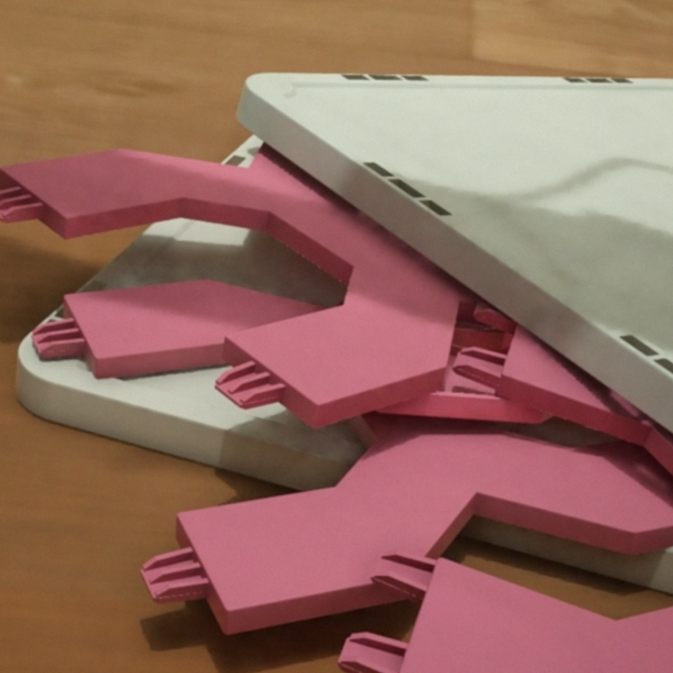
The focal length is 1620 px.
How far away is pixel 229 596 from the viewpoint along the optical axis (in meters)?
0.395

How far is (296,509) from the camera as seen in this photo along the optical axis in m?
0.428

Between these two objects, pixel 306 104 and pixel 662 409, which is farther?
pixel 306 104

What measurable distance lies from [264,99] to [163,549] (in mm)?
188

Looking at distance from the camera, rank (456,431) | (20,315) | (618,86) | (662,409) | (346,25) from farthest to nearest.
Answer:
(346,25)
(618,86)
(20,315)
(456,431)
(662,409)

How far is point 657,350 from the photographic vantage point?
44.7cm

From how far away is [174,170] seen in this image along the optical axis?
1.793 ft

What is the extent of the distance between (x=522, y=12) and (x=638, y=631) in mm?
560

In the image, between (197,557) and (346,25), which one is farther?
(346,25)

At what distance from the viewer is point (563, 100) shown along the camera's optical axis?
0.664 metres

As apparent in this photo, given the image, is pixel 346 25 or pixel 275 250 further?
pixel 346 25

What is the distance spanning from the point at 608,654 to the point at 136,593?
0.126 meters

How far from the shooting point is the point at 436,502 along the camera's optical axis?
1.431 feet

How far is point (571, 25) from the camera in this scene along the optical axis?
874 mm

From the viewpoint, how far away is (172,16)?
2.715 ft

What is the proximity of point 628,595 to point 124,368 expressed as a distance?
0.164 meters

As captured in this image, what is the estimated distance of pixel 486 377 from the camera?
0.459 metres

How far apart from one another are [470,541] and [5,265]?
0.699ft

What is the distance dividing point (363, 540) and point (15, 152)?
1.014ft

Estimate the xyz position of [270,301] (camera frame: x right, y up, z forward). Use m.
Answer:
(-0.021, 0.011, 0.526)

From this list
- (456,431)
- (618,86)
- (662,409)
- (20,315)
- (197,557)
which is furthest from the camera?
(618,86)

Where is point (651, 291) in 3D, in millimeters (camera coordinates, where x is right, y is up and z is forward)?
(96, 14, 491)

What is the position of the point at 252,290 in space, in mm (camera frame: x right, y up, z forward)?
(-27, 15, 531)
